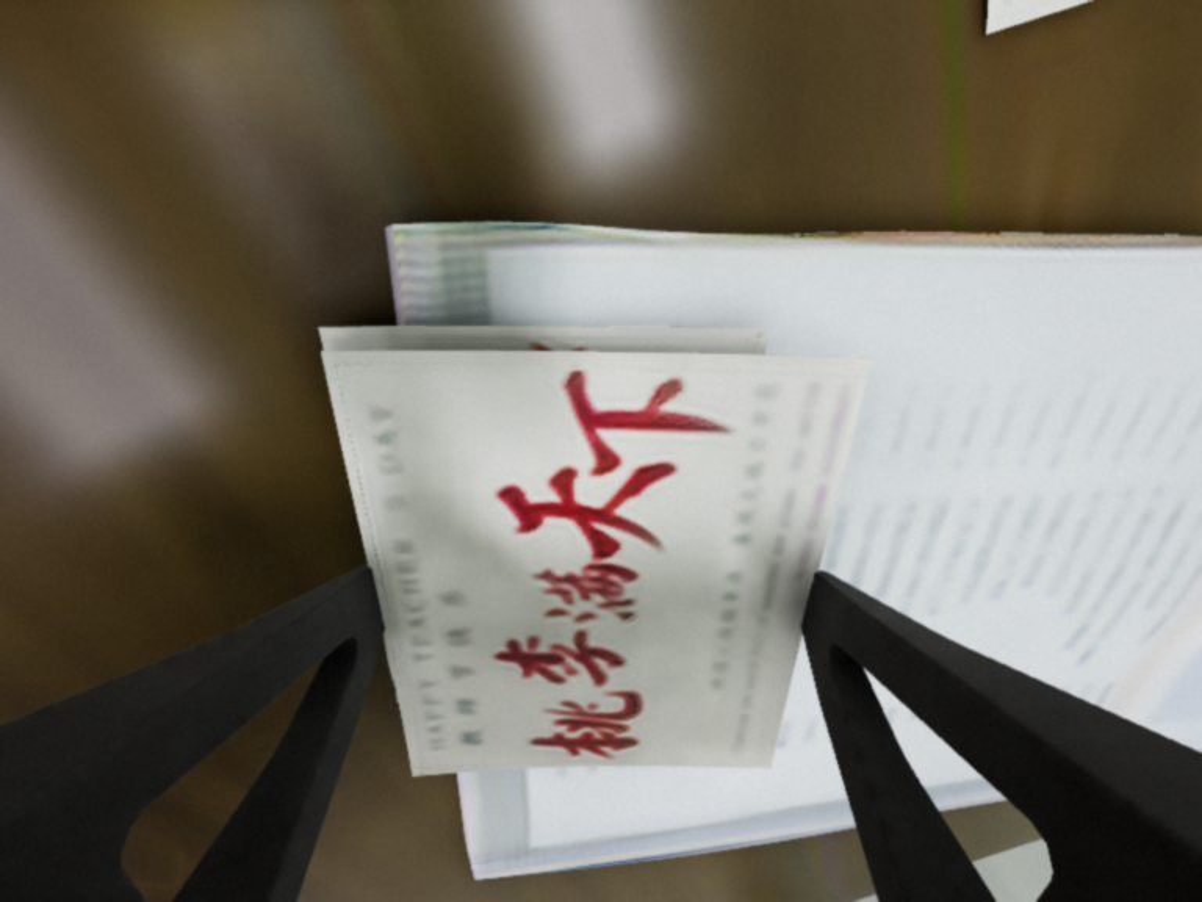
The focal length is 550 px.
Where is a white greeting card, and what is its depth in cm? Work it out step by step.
Position in the image: (651, 514)
Edges: (368, 563), (819, 563)
Size in the image = 819 − 368 = 451 px
Actual size ≈ 9.0 cm
Distance from the camera = focal length × actual size / size in the image = 550 × 9.0 / 451 = 11.0 cm
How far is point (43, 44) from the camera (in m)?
0.09
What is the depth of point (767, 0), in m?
0.10
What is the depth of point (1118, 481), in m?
0.16
